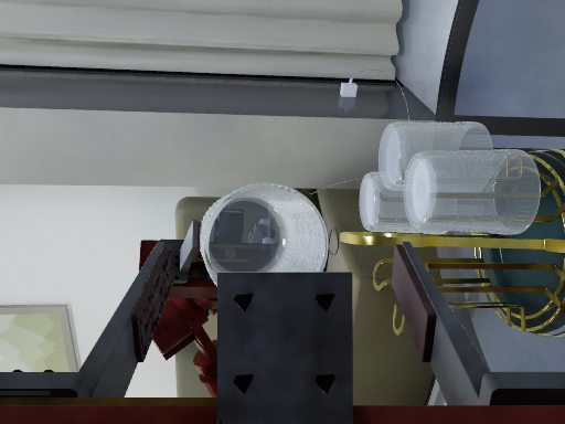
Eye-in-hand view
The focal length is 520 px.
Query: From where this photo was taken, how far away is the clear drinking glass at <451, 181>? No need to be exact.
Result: Around 44 cm
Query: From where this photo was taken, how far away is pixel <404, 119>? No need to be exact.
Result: Around 182 cm
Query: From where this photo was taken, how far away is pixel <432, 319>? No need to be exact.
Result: Around 17 cm
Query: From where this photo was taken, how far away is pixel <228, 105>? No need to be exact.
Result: Around 182 cm
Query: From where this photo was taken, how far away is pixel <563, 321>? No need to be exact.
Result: Around 50 cm
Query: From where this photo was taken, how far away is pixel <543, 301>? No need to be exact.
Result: Around 55 cm
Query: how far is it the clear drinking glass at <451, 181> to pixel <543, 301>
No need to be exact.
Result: Around 21 cm
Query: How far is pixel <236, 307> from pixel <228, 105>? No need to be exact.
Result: Around 177 cm
